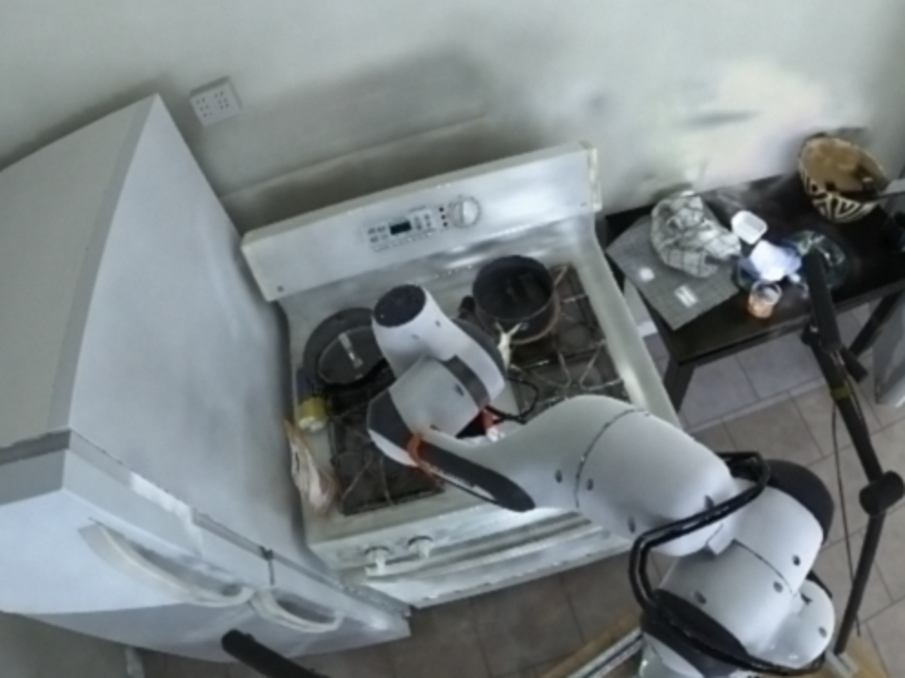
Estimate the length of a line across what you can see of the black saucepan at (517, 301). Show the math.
Physical span: about 18.2 cm
Edge pixels: (495, 258), (535, 334)
Apparent span = sqrt((535 - 495)^2 + (334 - 258)^2) = 86 px
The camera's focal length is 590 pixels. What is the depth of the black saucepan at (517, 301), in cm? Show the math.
Depth = focal length * physical span / apparent span = 590 * 18.2 / 86 = 124.9 cm
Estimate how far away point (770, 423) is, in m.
2.02
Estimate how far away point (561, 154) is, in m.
1.16
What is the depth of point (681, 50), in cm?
126.2
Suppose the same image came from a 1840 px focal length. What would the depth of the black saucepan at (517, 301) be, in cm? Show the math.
Depth = focal length * physical span / apparent span = 1840 * 18.2 / 86 = 389.4 cm
